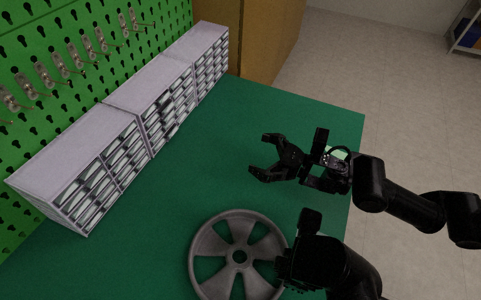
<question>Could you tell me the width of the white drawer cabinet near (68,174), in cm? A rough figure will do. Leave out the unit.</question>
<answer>26</answer>
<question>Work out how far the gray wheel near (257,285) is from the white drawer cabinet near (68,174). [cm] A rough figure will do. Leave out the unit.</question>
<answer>58</answer>
